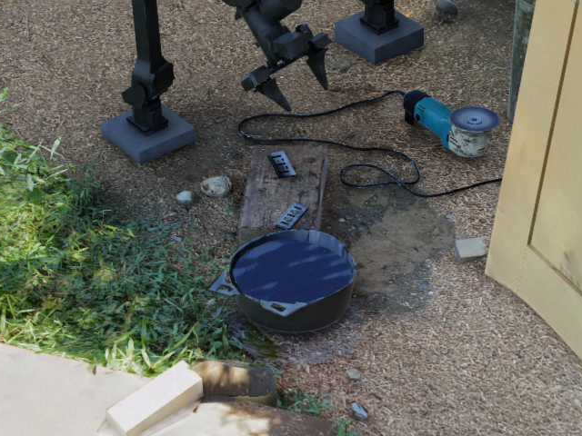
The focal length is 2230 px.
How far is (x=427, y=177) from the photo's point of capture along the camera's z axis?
4.459 metres

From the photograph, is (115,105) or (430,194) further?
(115,105)

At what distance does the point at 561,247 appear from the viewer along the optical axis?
3.966 metres

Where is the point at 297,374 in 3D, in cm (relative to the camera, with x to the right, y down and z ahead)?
(1.2, 27.9, 396.9)

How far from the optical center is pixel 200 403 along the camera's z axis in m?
3.788

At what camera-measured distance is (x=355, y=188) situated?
4.462m

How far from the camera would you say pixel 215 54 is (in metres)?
4.905

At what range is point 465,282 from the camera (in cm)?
417.1

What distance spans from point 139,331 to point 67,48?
109.5cm

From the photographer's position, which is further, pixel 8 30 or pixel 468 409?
pixel 8 30

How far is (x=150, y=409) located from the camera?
3711 millimetres

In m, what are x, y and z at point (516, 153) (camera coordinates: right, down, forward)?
(0.407, -0.117, 4.023)

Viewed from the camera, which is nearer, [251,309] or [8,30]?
[251,309]

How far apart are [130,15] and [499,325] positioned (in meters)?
1.395

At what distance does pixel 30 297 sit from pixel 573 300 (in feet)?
3.235

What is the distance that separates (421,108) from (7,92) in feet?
2.941

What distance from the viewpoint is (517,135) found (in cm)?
401.1
